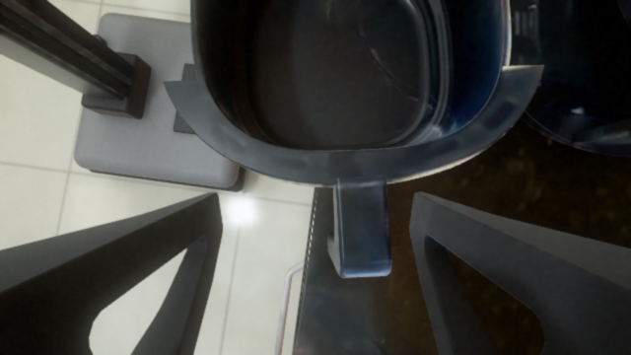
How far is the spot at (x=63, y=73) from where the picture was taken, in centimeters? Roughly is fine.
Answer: 74 centimeters
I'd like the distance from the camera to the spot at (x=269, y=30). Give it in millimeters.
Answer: 291 millimeters
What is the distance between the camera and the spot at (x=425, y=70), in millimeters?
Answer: 287 millimeters
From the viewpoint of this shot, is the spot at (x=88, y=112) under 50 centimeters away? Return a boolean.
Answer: false
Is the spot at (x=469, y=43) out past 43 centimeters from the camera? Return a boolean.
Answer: false
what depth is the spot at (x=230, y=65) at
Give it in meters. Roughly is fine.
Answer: 0.26 meters
